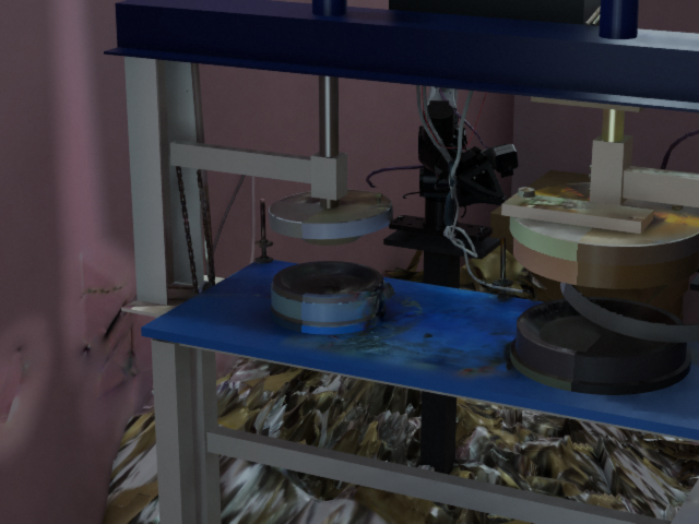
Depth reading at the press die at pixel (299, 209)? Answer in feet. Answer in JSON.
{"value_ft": 8.9}

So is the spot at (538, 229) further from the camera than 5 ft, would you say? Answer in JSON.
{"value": true}

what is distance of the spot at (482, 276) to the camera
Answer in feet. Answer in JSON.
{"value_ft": 14.2}

